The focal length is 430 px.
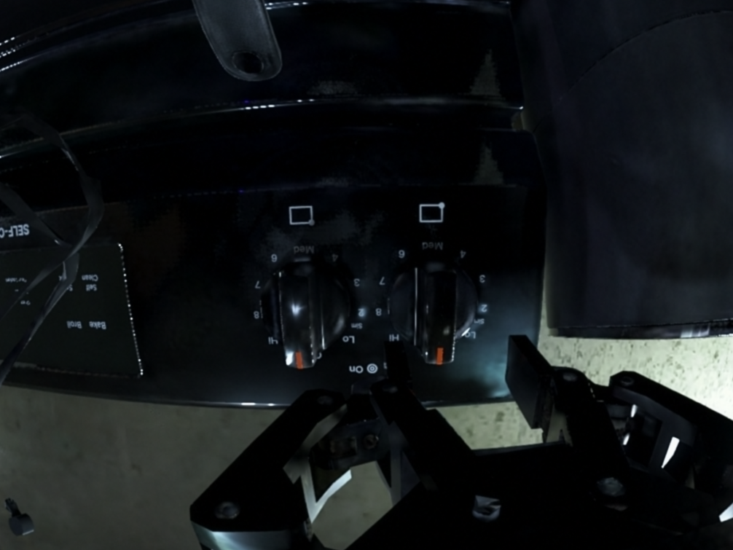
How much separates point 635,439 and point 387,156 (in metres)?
0.191

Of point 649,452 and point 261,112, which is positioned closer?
point 649,452

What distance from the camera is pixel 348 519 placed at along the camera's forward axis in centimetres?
36.9

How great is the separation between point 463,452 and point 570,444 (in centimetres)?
2.6

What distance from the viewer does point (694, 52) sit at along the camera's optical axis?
0.123m

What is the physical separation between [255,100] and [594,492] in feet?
0.873

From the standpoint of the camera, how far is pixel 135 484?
0.374 metres

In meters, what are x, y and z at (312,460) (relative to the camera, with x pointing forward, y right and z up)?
(0.120, -0.017, -0.056)

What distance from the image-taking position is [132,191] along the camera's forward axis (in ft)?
0.782

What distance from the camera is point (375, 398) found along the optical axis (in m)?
0.114

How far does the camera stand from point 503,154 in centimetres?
23.9

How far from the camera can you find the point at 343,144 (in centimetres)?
24.4

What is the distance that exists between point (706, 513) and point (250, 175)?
9.84 inches

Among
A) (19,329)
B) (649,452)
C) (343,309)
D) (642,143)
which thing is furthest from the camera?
(19,329)

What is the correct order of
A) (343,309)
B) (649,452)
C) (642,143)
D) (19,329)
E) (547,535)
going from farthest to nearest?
1. (19,329)
2. (343,309)
3. (642,143)
4. (649,452)
5. (547,535)

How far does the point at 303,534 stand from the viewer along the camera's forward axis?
69 mm

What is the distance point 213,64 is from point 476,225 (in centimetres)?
20.4

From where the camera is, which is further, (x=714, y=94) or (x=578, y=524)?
(x=714, y=94)

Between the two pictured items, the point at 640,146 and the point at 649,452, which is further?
the point at 640,146

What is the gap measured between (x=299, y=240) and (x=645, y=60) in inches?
7.90

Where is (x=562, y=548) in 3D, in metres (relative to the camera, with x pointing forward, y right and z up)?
(0.059, 0.034, -0.048)

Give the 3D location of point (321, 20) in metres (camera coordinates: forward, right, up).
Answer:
(0.254, -0.033, 0.172)

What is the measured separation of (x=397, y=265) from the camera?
243mm
